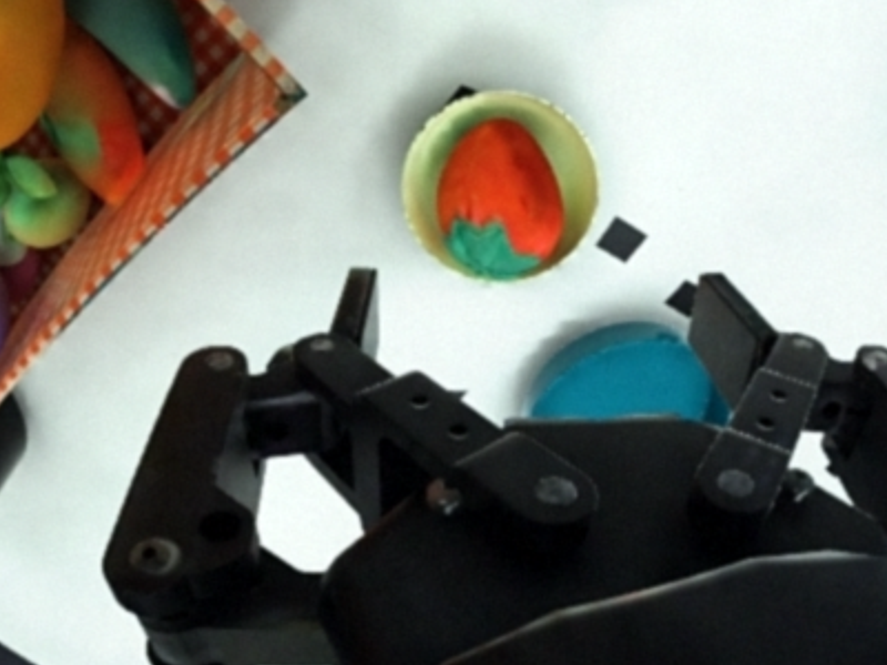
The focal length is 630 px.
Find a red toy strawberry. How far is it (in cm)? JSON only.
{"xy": [491, 229], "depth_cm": 23.0}
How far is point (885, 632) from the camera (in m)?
0.031
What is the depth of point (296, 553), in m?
0.390
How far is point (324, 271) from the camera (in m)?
0.306
